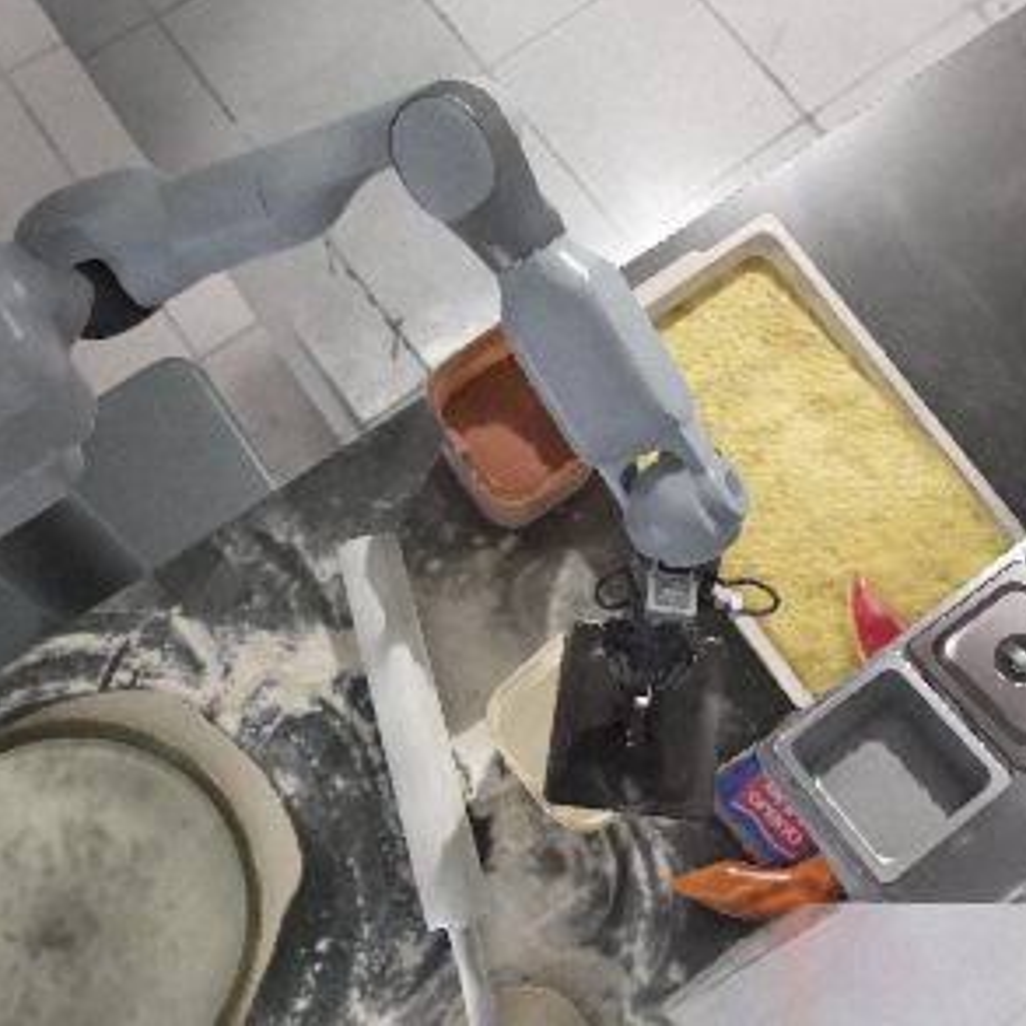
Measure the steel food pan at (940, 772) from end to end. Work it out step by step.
Actual span ≈ 17.2 cm
Endpoints: (833, 693), (950, 836)
Span in pixels = √((950 − 833)² + (836 − 693)²) = 185 px
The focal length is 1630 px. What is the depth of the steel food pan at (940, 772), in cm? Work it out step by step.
Distance = focal length × actual span / span in pixels = 1630 × 17.2 / 185 = 151.5 cm
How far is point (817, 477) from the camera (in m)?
1.838
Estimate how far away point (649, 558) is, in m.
1.374
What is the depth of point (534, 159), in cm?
304.9
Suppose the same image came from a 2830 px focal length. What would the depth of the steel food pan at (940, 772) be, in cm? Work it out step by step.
Distance = focal length × actual span / span in pixels = 2830 × 17.2 / 185 = 263.1 cm
